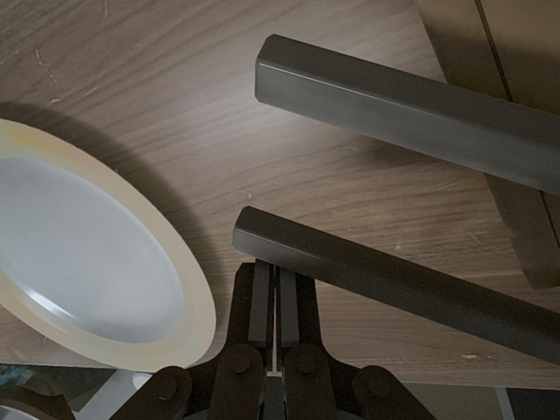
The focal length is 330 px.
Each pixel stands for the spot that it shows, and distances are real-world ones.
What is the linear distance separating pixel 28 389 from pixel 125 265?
1543mm

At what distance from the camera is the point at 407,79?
75 mm

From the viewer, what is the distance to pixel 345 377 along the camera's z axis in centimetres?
9.1

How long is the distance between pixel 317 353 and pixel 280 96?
0.069m

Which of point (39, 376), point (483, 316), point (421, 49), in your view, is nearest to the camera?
point (483, 316)

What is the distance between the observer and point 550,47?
8.5cm

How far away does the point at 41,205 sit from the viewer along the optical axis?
0.259 m

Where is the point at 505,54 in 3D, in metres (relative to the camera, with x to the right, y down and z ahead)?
(0.060, -0.041, 0.088)

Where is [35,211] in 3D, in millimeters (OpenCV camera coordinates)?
(-195, 1, 266)

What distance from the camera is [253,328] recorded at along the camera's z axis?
3.84 inches

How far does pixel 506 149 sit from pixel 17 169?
0.965 ft

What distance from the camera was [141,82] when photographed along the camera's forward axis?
0.598ft

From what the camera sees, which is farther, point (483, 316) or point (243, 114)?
point (243, 114)

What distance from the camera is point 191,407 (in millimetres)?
86

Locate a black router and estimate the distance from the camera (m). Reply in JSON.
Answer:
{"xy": [356, 93], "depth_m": 0.074}

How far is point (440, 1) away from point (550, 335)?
97mm

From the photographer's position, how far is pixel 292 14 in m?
0.146

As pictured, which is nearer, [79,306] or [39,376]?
[79,306]
